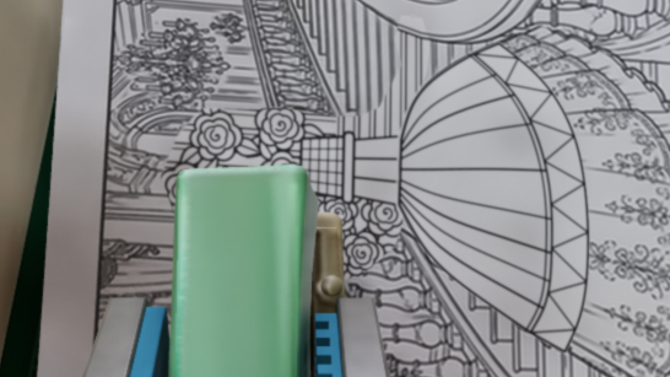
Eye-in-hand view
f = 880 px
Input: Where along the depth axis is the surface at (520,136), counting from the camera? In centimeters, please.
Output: That's 26.5 centimeters.
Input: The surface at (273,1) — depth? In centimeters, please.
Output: About 25.6 centimeters from the camera.
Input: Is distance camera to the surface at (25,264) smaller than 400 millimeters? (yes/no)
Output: yes
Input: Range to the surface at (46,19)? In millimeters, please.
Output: It's 247 millimeters away.
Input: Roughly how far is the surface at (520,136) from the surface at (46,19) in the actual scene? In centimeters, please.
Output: Around 14.2 centimeters, point to point.
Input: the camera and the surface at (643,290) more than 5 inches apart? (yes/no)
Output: yes
